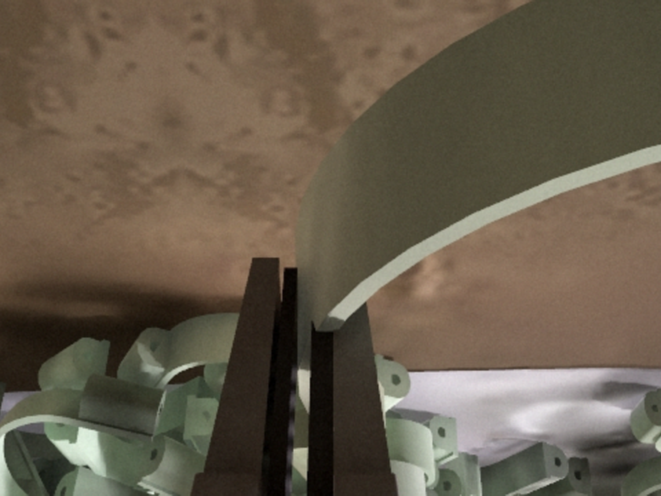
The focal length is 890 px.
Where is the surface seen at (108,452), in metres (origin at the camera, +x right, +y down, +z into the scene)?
(-0.099, 0.091, 0.398)

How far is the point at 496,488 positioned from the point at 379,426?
39.3 cm

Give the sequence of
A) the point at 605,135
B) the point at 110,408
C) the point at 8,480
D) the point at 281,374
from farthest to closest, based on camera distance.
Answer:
the point at 8,480 → the point at 110,408 → the point at 281,374 → the point at 605,135

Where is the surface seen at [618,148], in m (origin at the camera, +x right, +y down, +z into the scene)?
(0.029, -0.010, 0.091)

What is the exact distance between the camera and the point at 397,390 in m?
0.375

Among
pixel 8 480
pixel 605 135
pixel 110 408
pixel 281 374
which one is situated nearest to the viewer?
pixel 605 135

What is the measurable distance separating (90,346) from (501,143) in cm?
29.4

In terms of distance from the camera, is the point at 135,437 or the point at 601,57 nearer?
the point at 601,57

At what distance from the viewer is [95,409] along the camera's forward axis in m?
0.343

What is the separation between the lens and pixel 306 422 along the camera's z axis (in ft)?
0.548

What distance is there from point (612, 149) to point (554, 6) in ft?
0.070

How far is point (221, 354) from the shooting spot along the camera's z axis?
1.121 ft

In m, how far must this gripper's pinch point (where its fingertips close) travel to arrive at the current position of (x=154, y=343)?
0.231

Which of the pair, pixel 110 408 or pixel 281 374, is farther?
pixel 110 408

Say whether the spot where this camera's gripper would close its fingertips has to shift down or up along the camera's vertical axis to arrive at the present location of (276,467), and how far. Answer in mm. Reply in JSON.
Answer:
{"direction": "down", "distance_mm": 18}

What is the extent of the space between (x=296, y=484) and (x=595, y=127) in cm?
28.6

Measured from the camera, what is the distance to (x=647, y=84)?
92mm

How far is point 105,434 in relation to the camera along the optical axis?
0.397 metres

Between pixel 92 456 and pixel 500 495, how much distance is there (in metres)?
0.216

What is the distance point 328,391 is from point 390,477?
0.77 inches

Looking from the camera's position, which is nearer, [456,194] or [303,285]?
[456,194]

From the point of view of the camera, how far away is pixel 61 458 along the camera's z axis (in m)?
0.444

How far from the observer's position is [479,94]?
0.104 m

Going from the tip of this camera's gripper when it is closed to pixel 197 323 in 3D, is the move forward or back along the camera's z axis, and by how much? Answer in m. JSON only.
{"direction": "forward", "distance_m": 0.214}

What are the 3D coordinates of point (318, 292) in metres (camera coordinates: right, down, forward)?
(-0.002, 0.006, 0.123)

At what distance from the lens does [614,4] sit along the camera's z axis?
0.322 feet

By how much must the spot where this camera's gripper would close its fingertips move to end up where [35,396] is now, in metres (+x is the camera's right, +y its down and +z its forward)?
(-0.115, 0.052, 0.222)
